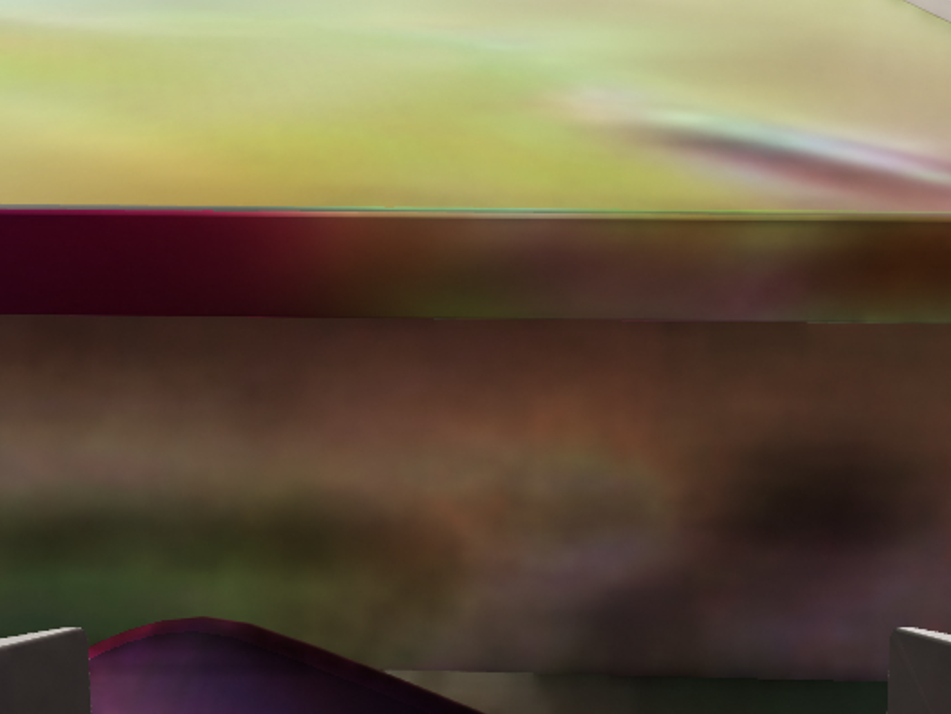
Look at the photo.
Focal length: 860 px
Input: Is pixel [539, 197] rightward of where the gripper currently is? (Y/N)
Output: Y.
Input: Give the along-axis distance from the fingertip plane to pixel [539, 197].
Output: 145 mm.
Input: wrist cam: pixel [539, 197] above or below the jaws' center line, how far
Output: Up: 60 mm.
